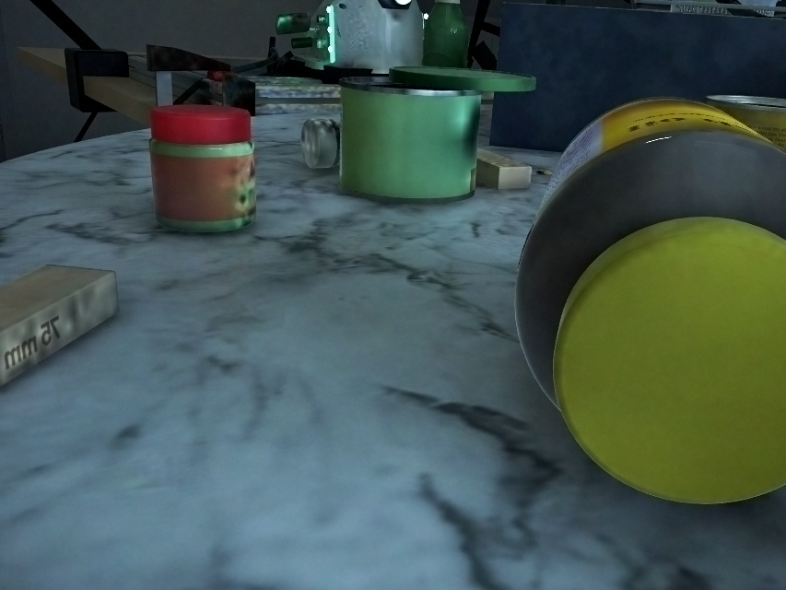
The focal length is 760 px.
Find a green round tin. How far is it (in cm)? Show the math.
Location: (390, 147)
Endpoints: (340, 135), (477, 146)
Apparent span = √((477 − 340)² + (146 − 135)²) = 137 px
Real span ≈ 8.0 cm
Depth = focal length × real span ÷ apparent span = 760 × 8.0 ÷ 137 = 44.4 cm
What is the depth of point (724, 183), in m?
0.155
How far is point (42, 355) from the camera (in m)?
0.218
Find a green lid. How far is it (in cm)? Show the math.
Location: (484, 79)
Endpoints: (388, 74), (535, 83)
Apparent span = √((535 − 388)² + (83 − 74)²) = 147 px
Real span ≈ 8.8 cm
Depth = focal length × real span ÷ apparent span = 760 × 8.8 ÷ 147 = 45.5 cm
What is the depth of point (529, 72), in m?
0.638
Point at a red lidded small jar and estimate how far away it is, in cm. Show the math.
Location: (223, 179)
Endpoints: (152, 184), (255, 184)
Apparent span = 255 − 152 = 103 px
Real span ≈ 4.5 cm
Depth = focal length × real span ÷ apparent span = 760 × 4.5 ÷ 103 = 33.2 cm
